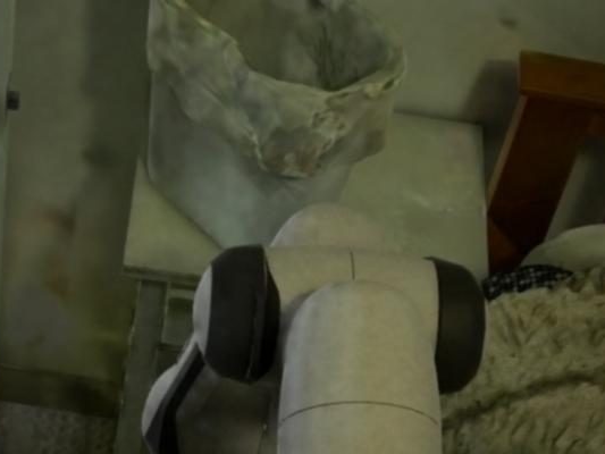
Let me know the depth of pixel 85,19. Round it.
Pixel 85,19 is at a depth of 2.1 m.

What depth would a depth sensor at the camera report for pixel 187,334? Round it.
Pixel 187,334 sits 2.0 m from the camera.

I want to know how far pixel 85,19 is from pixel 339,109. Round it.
Straight-line distance, pixel 85,19 to pixel 339,109: 0.5 m.

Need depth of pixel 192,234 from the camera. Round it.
The image puts pixel 192,234 at a depth of 2.0 m.

